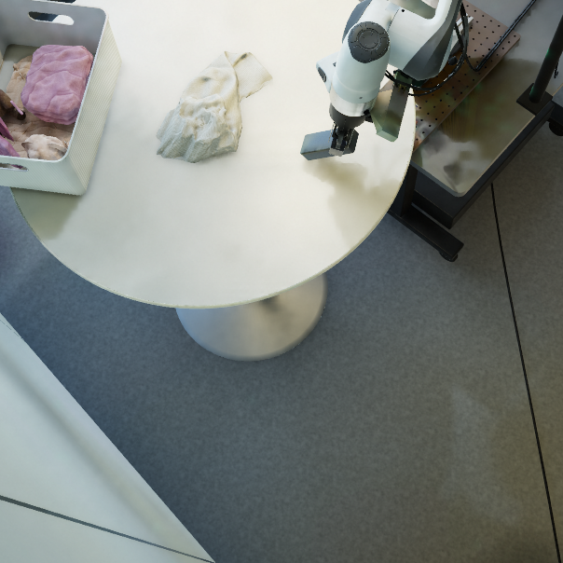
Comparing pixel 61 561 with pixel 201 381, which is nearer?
pixel 61 561

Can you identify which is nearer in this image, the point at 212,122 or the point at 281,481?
the point at 212,122

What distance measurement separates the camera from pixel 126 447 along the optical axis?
102.57 inches

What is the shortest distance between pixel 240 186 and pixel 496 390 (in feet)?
4.384

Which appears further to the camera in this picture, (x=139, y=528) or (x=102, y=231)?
(x=102, y=231)

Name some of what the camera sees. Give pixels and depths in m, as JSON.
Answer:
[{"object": "beige cloth", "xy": [209, 133], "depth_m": 1.701}]

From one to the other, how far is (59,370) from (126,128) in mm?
1206

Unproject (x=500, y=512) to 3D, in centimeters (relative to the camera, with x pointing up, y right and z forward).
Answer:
(-72.1, 68.3, 247.7)

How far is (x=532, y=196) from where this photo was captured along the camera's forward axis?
113.07 inches

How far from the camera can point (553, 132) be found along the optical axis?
2946 mm

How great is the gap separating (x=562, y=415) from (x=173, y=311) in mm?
1345

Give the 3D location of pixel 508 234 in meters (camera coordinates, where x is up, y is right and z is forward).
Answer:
(0.168, 0.811, 2.821)

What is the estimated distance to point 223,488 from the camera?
2543 millimetres

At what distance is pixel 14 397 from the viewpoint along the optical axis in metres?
1.439

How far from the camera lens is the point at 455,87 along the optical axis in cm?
199.4

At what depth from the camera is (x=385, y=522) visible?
2482 millimetres

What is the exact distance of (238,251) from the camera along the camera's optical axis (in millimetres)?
1650

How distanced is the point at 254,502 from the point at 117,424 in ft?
1.693
